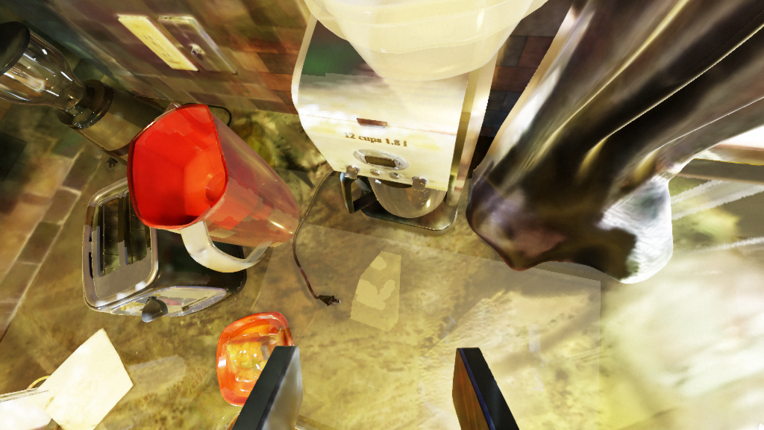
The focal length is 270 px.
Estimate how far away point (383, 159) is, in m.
0.282
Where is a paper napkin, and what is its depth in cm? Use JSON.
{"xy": [91, 389], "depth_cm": 55.7}
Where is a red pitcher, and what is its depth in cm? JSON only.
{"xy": [248, 205], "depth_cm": 40.7}
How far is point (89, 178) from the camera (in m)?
0.742
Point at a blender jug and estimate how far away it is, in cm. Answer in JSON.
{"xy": [41, 68], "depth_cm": 48.9}
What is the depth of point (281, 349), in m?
0.079
